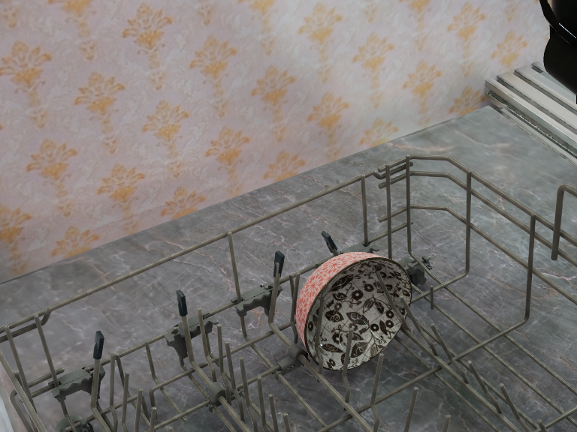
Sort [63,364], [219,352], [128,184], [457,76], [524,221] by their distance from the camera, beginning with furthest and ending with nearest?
1. [457,76]
2. [128,184]
3. [524,221]
4. [63,364]
5. [219,352]

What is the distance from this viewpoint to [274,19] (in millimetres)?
1198

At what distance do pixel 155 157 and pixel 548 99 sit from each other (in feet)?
1.73

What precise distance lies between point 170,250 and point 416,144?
350 millimetres

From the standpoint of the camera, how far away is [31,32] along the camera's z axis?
107.2 centimetres

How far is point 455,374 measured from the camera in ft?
2.93

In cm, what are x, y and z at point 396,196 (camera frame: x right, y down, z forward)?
(12.8, -2.4, 119.4)

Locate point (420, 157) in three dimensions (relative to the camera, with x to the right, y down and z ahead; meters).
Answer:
(0.128, -0.057, 0.976)

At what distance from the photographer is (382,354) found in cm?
81.6

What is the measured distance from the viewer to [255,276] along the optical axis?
1.10m

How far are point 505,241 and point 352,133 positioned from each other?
1.019 feet

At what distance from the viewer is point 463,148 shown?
4.139ft

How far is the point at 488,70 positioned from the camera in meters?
1.39

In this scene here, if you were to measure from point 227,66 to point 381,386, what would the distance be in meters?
0.45

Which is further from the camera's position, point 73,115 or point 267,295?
point 73,115

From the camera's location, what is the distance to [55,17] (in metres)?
1.08

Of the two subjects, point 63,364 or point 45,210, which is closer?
point 63,364
